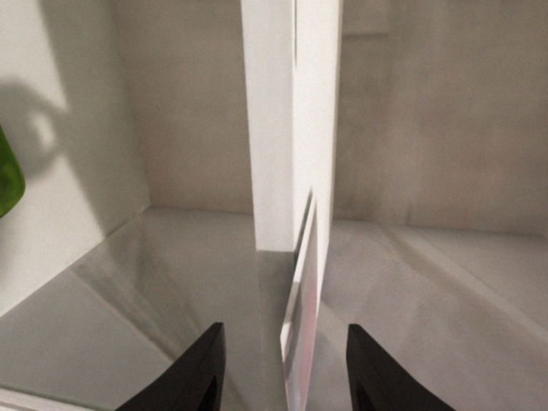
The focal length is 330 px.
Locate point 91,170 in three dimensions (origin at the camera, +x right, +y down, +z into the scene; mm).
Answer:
(-197, -37, 359)

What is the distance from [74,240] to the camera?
1.123ft

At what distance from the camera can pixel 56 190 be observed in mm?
317

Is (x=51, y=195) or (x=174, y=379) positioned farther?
(x=51, y=195)

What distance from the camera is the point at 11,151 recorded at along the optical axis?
9.62 inches

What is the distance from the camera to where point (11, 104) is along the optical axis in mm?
270

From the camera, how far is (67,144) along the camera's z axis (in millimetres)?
326

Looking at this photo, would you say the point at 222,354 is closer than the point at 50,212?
Yes

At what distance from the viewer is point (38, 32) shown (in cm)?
28.9

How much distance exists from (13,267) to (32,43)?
19.1 cm

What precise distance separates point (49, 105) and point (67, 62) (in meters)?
0.049

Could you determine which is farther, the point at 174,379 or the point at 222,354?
the point at 222,354

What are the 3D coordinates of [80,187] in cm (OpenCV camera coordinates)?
(-20.1, -1.9, 34.5)

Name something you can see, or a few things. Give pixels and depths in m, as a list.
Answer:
- packet (295,353): 0.115 m

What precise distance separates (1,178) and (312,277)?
230 mm

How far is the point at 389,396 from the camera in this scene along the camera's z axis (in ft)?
0.215

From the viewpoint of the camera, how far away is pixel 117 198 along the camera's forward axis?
1.317ft

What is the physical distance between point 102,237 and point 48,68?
0.181 meters
